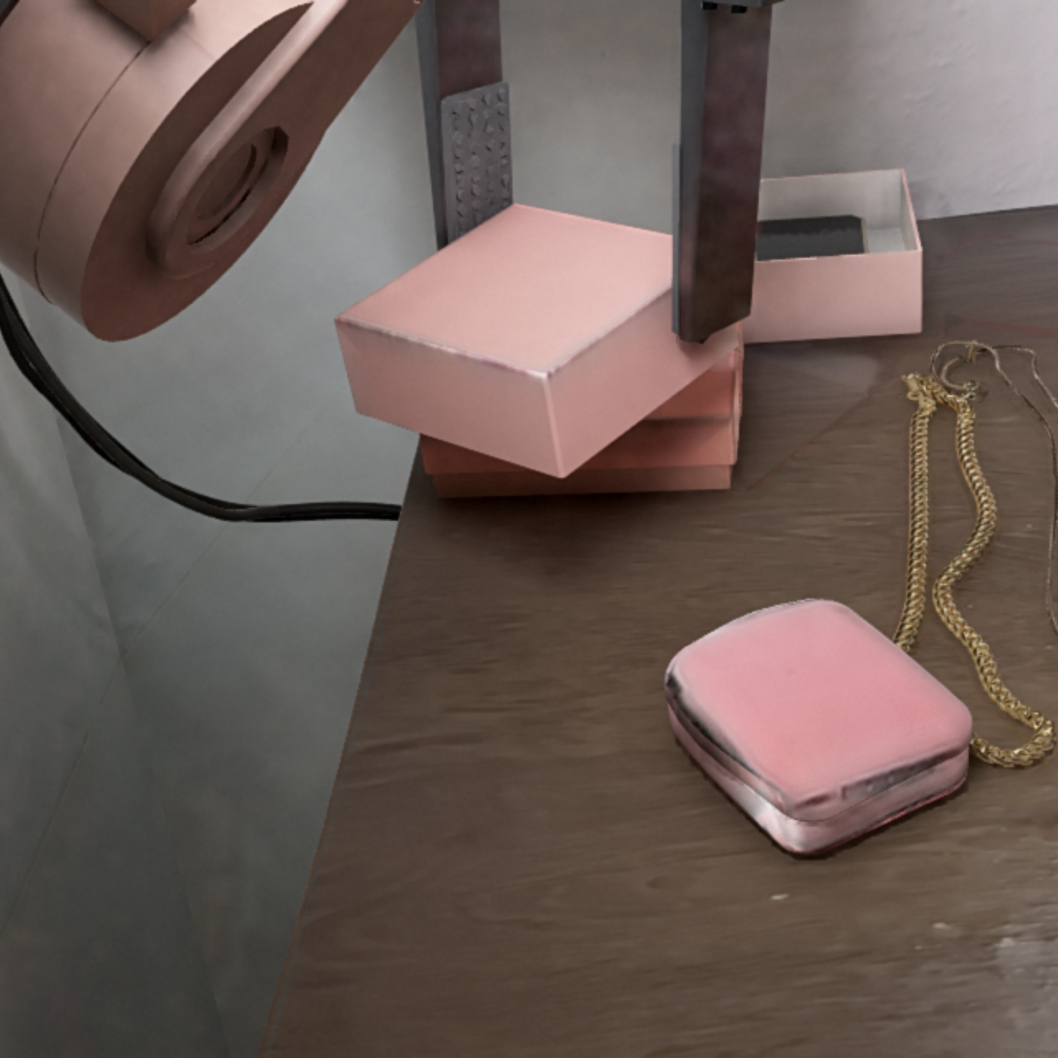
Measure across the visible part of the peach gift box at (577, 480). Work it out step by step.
Actual span ≈ 8.7 cm
Edge pixels: (434, 485), (732, 476)
Apparent span = √((732 - 434)² + (485 - 476)²) = 298 px
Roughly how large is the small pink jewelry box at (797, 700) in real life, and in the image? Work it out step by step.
Actual span ≈ 6.3 cm
Edge pixels: (723, 626), (908, 811)
Apparent span = √((908 - 723)² + (811 - 626)²) = 262 px
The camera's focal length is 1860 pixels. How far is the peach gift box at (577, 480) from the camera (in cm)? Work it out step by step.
Depth = focal length × actual span / apparent span = 1860 × 8.7 / 298 = 54.3 cm
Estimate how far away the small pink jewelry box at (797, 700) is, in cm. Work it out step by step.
Depth = focal length × actual span / apparent span = 1860 × 6.3 / 262 = 44.7 cm
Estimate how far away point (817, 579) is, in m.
0.495
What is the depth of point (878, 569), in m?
0.495
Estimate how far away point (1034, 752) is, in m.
0.421
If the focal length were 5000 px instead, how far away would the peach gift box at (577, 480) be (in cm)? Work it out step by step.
Depth = focal length × actual span / apparent span = 5000 × 8.7 / 298 = 146.0 cm
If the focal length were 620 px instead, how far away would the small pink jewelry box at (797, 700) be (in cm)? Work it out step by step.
Depth = focal length × actual span / apparent span = 620 × 6.3 / 262 = 14.9 cm
